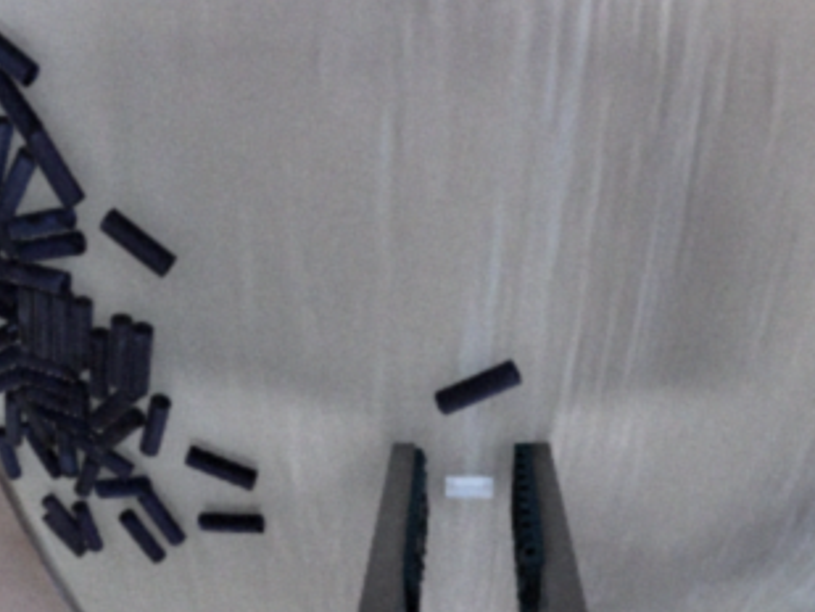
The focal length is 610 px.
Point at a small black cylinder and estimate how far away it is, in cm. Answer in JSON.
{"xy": [491, 378], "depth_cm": 14.1}
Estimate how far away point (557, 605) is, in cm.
10.2
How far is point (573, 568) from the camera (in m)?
0.111
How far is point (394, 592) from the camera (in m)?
0.105
